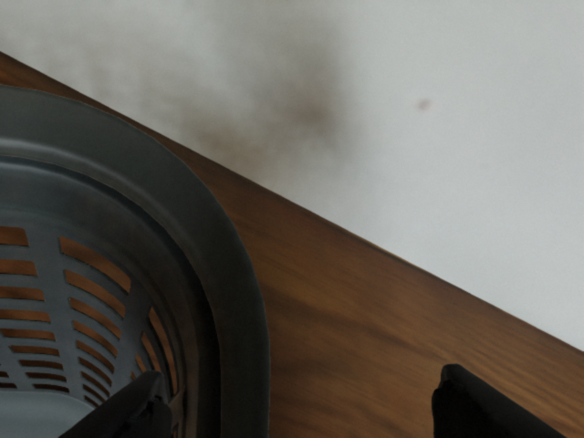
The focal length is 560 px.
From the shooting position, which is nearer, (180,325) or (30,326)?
(180,325)

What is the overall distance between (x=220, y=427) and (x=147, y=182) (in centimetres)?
6.2

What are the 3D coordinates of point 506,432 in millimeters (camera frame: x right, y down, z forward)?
(26, 26, 69)

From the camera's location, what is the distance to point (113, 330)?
398mm

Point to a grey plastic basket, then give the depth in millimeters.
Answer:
(48, 163), 148 millimeters

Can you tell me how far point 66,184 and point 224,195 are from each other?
31.7 cm

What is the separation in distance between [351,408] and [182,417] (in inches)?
11.39

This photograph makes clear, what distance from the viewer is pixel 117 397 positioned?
8.2 centimetres

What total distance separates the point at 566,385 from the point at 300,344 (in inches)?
8.83

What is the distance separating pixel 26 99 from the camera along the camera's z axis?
14.6cm

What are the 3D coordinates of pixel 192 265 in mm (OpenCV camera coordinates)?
(-25, 12, 141)

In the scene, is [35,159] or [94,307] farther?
[94,307]

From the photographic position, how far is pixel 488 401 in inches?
3.12

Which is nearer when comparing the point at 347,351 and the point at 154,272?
the point at 154,272

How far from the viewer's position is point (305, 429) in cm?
39.9

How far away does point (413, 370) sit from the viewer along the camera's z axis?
1.432ft

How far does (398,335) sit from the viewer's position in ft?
1.464

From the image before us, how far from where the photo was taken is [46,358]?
0.907 feet
